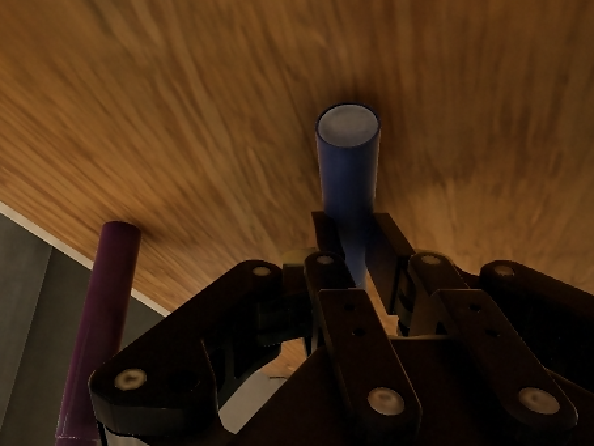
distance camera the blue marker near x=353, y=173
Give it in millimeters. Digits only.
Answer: 136
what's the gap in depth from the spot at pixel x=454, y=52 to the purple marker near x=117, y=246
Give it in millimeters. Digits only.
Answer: 68
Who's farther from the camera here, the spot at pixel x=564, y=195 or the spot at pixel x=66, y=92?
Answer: spot at pixel x=564, y=195
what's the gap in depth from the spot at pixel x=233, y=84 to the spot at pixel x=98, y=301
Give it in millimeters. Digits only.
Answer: 46
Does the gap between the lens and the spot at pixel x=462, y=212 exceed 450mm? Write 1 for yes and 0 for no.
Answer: 0
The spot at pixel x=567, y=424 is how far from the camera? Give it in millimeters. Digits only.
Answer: 71
